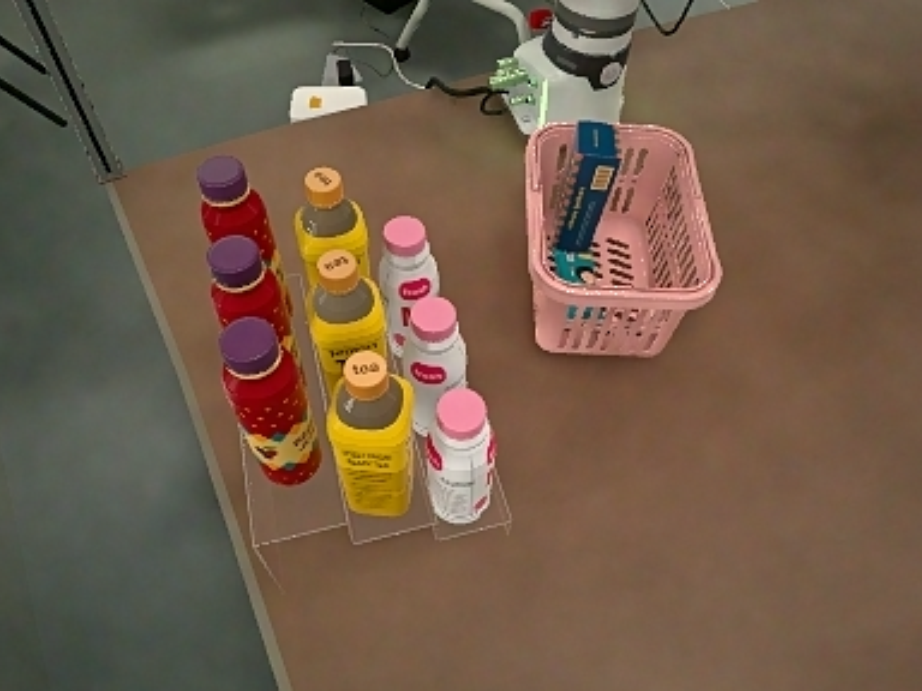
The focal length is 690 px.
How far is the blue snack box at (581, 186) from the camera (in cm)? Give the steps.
Physical span ≈ 6.0 cm
Endpoints: (562, 182), (609, 194)
Apparent span = sqrt((609 - 562)^2 + (194 - 182)^2) = 49 px
Distance from the camera = focal length * physical span / apparent span = 690 * 6.0 / 49 = 84.5 cm
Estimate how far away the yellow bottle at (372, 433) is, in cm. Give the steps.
Physical span ≈ 6.2 cm
Endpoints: (328, 433), (412, 433)
Apparent span = 412 - 328 = 84 px
Distance from the camera = focal length * physical span / apparent span = 690 * 6.2 / 84 = 50.9 cm
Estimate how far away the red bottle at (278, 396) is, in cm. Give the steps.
Physical span ≈ 4.9 cm
Endpoints: (237, 416), (302, 386)
Apparent span = sqrt((302 - 237)^2 + (416 - 386)^2) = 72 px
Distance from the camera = focal length * physical span / apparent span = 690 * 4.9 / 72 = 47.0 cm
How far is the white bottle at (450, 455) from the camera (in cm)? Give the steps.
Physical span ≈ 5.6 cm
Endpoints: (427, 455), (494, 455)
Apparent span = 494 - 427 = 67 px
Distance from the camera = focal length * physical span / apparent span = 690 * 5.6 / 67 = 57.7 cm
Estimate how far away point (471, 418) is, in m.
0.540
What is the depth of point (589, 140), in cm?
81.8
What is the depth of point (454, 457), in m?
0.565
